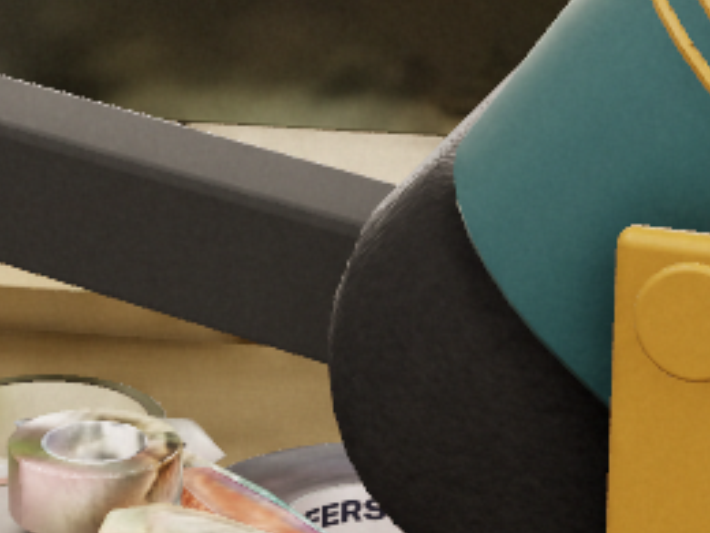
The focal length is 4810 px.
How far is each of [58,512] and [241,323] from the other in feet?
3.009

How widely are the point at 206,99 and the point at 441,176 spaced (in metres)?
1.121

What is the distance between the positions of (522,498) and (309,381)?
1.311 m

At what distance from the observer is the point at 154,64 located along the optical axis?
69.60 inches

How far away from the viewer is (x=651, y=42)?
24.22 inches

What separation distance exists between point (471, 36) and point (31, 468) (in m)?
0.230

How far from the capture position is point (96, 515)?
5.469 ft

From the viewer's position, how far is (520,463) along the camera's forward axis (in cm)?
63.4

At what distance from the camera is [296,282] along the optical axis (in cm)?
74.9

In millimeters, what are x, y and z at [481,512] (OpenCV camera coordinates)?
(17, 32, 637)

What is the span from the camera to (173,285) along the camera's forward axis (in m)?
0.766

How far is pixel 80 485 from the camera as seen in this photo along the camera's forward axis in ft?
5.456

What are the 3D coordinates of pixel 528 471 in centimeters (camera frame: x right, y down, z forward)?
(2.3, 2.7, 63.4)

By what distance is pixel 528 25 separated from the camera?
174.0cm
